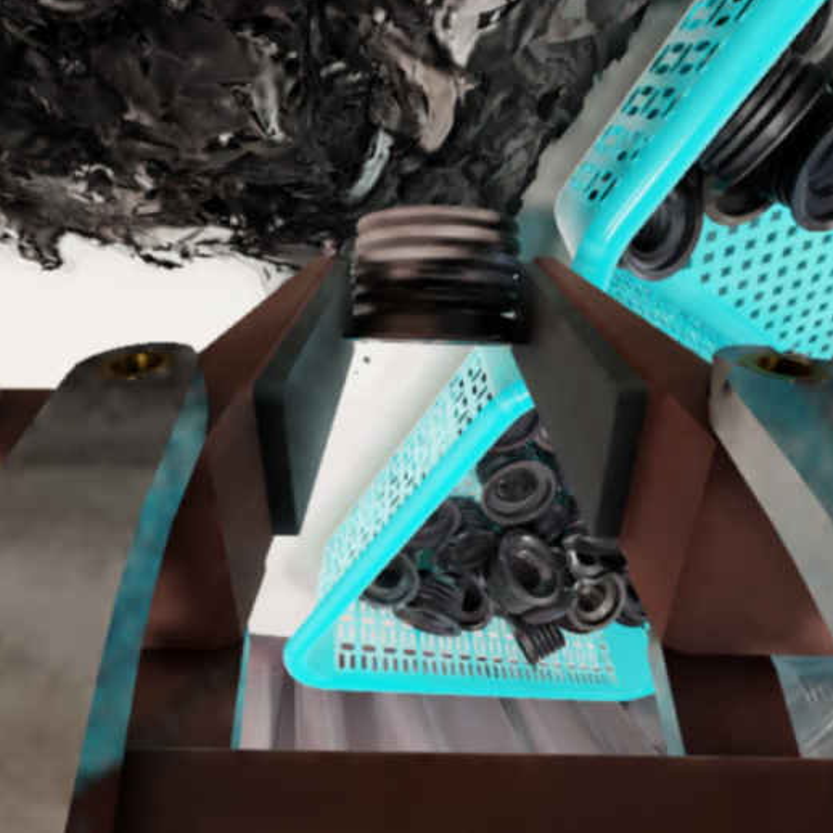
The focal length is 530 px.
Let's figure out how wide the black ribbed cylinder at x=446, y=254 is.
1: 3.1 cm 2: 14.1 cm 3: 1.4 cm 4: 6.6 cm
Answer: 1
